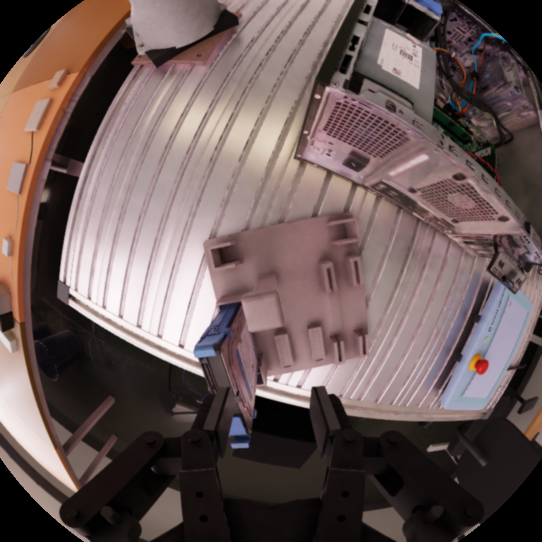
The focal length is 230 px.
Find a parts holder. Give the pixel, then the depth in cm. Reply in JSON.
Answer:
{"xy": [285, 269], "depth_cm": 30.4}

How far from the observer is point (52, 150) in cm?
36.0

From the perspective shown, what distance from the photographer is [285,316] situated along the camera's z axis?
1.028 ft

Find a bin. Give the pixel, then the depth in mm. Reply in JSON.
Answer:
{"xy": [49, 358], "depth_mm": 970}

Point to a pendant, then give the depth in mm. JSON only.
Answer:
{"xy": [487, 356], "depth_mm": 285}

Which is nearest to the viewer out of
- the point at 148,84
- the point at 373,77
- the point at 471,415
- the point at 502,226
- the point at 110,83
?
the point at 373,77

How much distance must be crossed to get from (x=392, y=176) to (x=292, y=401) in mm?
366

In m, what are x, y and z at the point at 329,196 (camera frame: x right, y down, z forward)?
(0.081, -0.103, 0.295)

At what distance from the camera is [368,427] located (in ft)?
3.983

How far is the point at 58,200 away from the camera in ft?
3.308

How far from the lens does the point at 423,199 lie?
0.747 feet

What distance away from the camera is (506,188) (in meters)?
0.224

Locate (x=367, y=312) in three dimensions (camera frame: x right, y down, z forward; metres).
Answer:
(0.145, 0.062, 0.318)

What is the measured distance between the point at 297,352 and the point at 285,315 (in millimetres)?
63

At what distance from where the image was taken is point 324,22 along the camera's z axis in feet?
0.793

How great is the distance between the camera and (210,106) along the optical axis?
0.276m

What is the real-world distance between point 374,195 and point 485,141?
12.48 inches

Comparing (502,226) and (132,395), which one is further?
(132,395)

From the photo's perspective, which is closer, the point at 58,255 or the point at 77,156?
the point at 77,156

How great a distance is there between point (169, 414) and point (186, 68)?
170.6 centimetres
